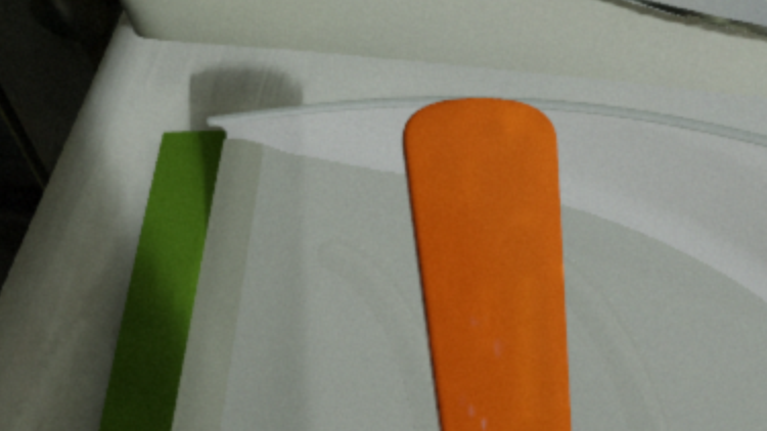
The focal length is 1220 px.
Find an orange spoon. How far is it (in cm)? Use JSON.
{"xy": [506, 174], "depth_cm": 17.6}
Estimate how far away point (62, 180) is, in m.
0.287
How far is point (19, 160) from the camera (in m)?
1.322
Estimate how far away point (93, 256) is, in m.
0.273
